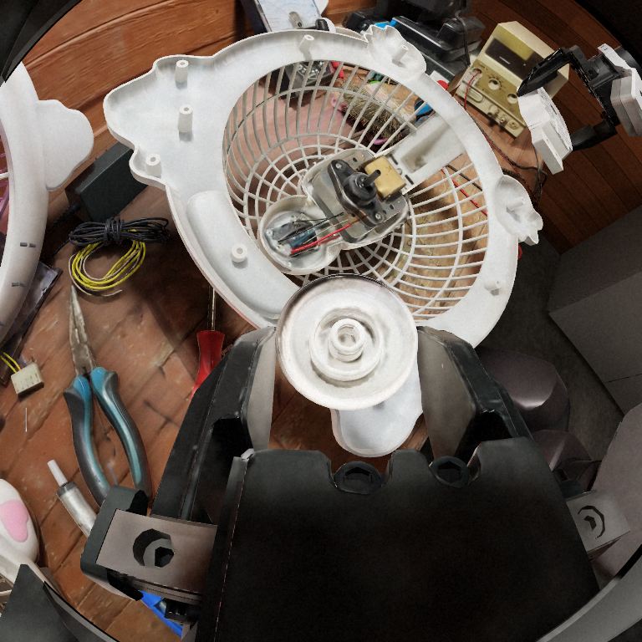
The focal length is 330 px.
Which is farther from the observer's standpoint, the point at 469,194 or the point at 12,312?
the point at 469,194

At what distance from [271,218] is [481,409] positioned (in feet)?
0.703

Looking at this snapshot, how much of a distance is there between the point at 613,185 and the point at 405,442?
1.627 m

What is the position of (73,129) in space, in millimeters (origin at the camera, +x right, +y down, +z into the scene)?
(-185, -143, 172)

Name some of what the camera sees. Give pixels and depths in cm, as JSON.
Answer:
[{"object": "round cap", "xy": [325, 350], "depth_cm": 11.2}, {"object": "white fan housing", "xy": [324, 212], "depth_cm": 26.0}, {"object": "long nose pliers", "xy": [83, 412], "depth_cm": 18.5}]

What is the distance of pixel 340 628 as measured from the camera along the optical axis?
18 millimetres

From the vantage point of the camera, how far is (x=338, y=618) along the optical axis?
0.75 inches

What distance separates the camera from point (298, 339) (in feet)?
0.367

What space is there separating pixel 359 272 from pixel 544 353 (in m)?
1.357

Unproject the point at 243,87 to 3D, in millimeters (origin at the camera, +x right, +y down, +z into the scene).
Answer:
(-49, -149, 173)

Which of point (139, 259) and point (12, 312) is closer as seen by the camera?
point (12, 312)

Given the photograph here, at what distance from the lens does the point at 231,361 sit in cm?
7.4

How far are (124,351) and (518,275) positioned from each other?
1.538 meters

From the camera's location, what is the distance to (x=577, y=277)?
1174 millimetres

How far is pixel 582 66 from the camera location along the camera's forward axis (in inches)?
6.79

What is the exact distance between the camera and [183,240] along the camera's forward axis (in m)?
0.140

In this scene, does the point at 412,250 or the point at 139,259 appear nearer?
the point at 139,259

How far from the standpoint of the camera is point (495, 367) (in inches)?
14.31
